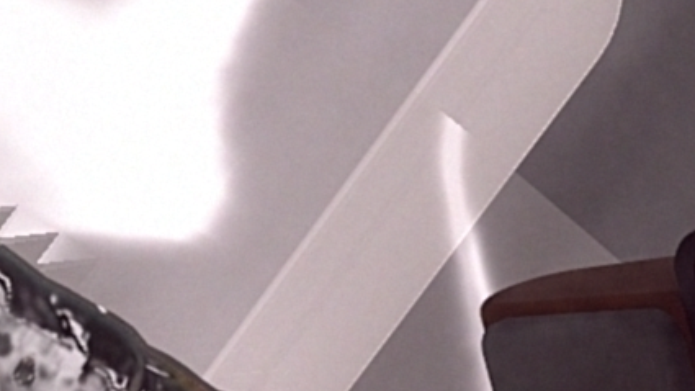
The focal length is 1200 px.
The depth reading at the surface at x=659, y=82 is 28.7 cm.
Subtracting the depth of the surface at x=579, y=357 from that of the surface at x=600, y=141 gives 17.5 cm.
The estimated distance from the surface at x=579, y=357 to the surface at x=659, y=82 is 18.6 cm.
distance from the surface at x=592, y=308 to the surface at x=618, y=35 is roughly 17.9 cm
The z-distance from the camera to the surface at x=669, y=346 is 10.7 cm.
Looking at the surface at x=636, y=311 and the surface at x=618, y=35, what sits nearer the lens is the surface at x=636, y=311.
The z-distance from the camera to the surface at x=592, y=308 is 11.6 cm.
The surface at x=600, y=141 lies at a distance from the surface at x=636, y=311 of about 18.3 cm.
